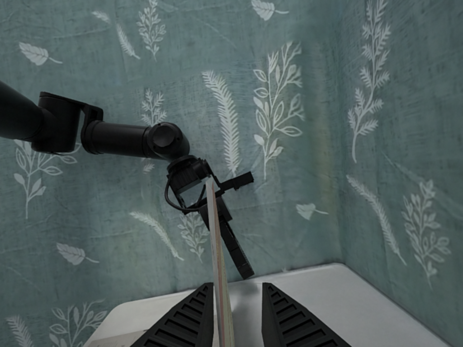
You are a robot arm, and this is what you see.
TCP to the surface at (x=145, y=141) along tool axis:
39.0 cm
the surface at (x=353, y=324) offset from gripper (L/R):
right: 19.3 cm
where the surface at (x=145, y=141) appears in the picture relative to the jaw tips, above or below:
above
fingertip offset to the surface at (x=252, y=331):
right: 3.2 cm, then down: 23.4 cm, then forward: 24.4 cm
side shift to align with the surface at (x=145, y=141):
left: 19.2 cm
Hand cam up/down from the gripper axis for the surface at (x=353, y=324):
down
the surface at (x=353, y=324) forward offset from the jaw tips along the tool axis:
22.4 cm
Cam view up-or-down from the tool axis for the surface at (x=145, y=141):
up
